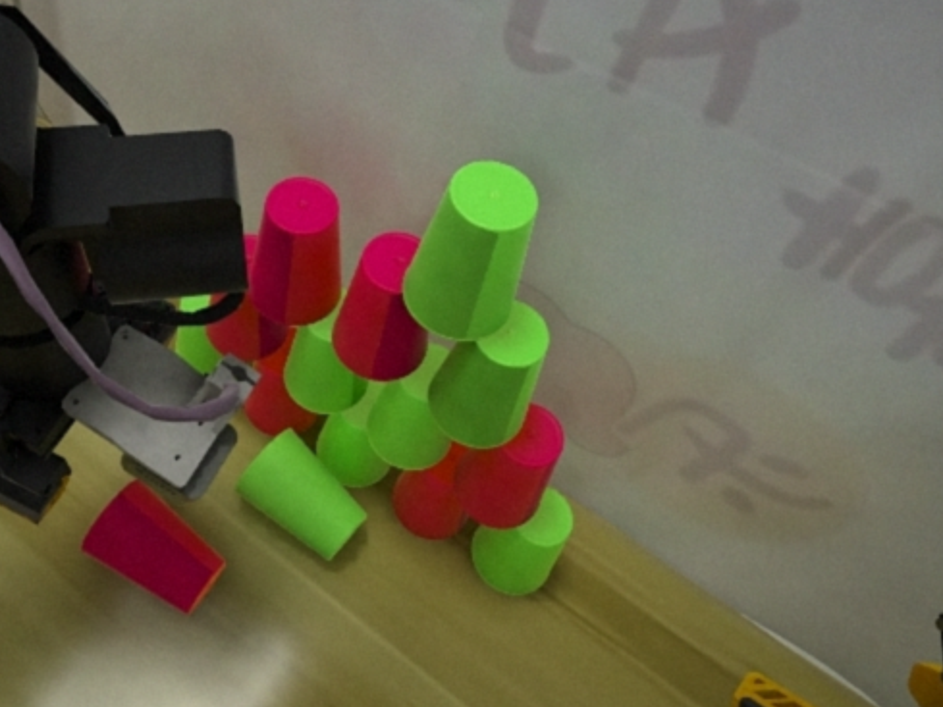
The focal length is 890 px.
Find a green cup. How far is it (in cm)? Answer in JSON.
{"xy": [490, 228], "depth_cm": 40.0}
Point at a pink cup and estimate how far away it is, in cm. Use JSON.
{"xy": [378, 343], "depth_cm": 51.2}
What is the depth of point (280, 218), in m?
0.497
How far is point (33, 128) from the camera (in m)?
0.314
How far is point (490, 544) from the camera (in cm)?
62.5
